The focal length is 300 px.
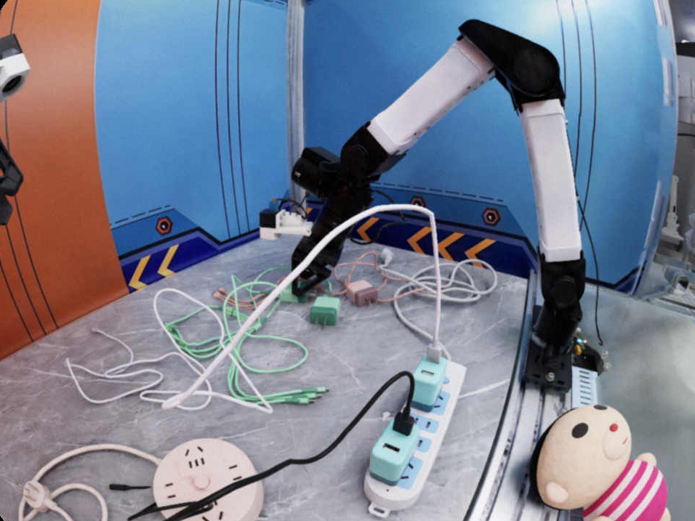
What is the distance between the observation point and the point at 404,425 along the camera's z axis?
192 mm

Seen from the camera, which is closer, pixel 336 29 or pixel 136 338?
pixel 136 338

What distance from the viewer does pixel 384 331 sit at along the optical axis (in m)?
0.441

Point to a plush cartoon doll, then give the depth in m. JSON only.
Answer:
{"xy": [587, 475], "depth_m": 0.131}

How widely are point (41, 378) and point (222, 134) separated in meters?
0.691

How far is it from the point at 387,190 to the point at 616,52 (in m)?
0.702

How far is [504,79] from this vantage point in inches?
12.18

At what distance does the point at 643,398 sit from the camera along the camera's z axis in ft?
0.788

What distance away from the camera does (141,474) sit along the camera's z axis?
0.650ft

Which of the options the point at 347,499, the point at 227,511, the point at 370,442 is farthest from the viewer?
the point at 370,442

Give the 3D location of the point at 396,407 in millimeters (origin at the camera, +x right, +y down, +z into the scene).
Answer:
(55, 167, 308)

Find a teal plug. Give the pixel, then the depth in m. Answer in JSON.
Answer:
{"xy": [394, 465], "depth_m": 0.176}

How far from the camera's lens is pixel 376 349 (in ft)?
1.324

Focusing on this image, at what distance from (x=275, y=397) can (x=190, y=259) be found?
0.534 meters

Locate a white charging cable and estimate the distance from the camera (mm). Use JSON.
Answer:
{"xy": [278, 289], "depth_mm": 146}

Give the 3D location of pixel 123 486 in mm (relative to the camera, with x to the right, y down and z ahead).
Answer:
(-221, 220, 173)

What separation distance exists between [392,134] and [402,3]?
1.782ft

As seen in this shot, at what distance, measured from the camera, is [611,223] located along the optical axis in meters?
0.483

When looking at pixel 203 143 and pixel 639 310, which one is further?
pixel 203 143

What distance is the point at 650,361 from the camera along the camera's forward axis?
296 mm

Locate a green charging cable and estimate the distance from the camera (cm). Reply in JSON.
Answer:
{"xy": [169, 328], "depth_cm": 42.4}
